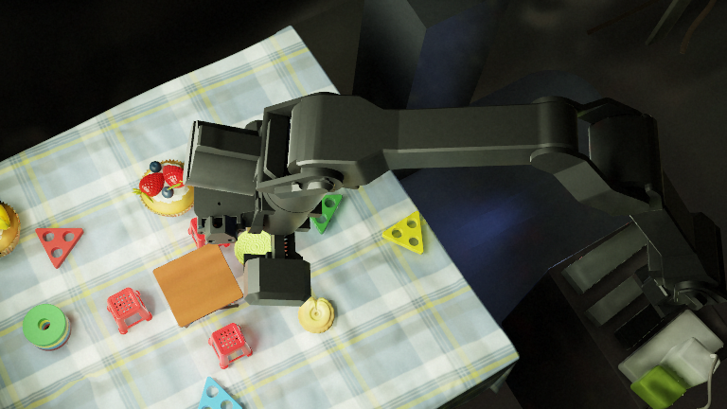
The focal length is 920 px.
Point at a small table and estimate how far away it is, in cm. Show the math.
Location: (216, 289)
Edge pixels: (167, 302), (231, 270)
Span in pixels = √((231 − 167)² + (302 − 270)²) = 72 px
True span ≈ 7.4 cm
Depth = focal length × true span / span in pixels = 920 × 7.4 / 72 = 94.6 cm
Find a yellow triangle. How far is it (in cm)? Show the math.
Location: (410, 233)
Edge pixels: (382, 237), (421, 232)
Span in pixels = √((421 − 382)² + (237 − 232)²) = 39 px
True span ≈ 4.5 cm
Depth = focal length × true span / span in pixels = 920 × 4.5 / 39 = 106.2 cm
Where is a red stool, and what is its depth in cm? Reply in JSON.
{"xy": [223, 355], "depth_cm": 97.9}
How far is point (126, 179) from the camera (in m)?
1.085
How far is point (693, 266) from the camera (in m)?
0.936
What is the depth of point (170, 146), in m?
1.104
